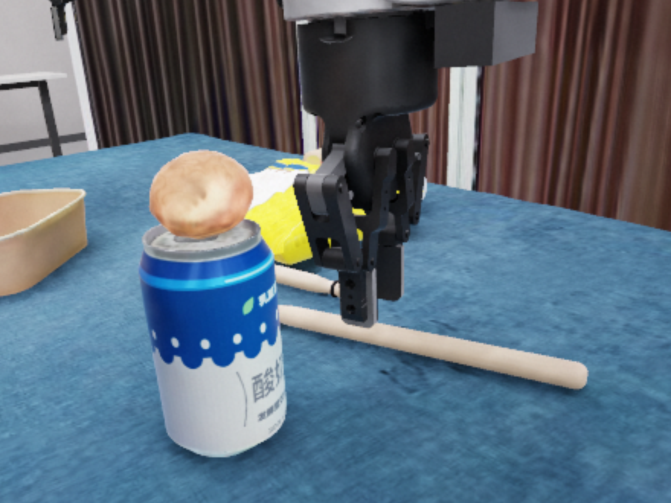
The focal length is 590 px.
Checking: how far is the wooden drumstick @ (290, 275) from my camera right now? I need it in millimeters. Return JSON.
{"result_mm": 482}
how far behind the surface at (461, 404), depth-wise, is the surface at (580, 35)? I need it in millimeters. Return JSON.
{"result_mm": 436}
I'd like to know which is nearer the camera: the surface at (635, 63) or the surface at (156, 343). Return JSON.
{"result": "surface at (156, 343)"}
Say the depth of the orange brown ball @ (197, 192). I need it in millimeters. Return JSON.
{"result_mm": 250}
